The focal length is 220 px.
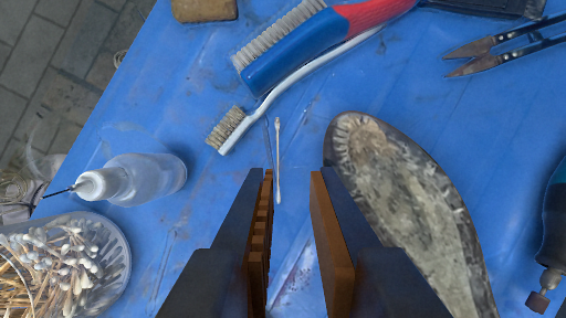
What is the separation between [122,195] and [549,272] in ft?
0.935

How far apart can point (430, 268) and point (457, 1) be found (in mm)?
201

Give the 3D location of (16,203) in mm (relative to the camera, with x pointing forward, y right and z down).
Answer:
(655, -778, 130)

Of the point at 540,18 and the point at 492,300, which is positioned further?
the point at 540,18

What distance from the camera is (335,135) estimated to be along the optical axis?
0.157m

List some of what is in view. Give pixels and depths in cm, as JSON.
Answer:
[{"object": "cotton swab", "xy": [278, 168], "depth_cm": 18.3}, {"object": "white glue bottle", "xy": [155, 178], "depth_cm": 13.8}, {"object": "thread snips", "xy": [480, 53], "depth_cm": 18.1}, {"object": "white small brush", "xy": [239, 133], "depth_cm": 17.7}]

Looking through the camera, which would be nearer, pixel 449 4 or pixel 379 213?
pixel 379 213

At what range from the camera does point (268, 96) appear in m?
0.180

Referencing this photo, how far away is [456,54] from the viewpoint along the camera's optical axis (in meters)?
0.181

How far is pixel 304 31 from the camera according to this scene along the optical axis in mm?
156

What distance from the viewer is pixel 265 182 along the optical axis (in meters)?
0.061

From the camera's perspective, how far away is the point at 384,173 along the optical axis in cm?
14.8

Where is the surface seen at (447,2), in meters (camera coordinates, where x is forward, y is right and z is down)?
(0.179, 0.131, -0.125)

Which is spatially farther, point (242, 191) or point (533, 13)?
point (533, 13)

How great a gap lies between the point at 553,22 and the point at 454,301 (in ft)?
0.739

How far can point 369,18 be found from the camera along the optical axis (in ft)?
0.542

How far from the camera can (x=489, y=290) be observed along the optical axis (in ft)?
0.437
